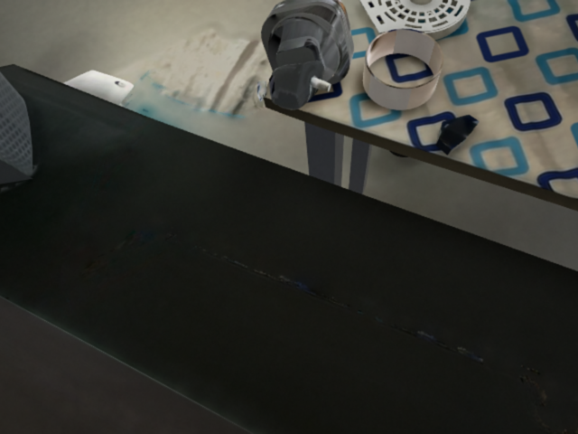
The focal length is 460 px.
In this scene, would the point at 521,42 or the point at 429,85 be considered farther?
the point at 521,42

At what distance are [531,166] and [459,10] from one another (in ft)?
0.709

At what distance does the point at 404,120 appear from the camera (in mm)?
489

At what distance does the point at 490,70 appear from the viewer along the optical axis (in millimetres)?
505

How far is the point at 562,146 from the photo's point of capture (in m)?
0.461

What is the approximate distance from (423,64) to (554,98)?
0.463 ft

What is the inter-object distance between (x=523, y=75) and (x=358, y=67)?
0.584 ft

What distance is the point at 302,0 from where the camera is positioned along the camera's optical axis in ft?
1.494

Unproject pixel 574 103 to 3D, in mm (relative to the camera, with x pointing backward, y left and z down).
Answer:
(-480, -298, -118)

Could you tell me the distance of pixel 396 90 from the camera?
1.528 ft

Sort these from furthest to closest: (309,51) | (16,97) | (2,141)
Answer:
(16,97)
(2,141)
(309,51)

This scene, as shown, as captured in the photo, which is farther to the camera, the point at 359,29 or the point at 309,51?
the point at 359,29

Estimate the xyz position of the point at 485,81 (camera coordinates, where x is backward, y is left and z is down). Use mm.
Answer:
(-500, -214, -147)

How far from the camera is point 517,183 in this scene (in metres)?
0.455

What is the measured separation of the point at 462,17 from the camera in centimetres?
52.0

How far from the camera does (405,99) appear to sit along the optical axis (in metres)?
0.476

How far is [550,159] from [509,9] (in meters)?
0.201
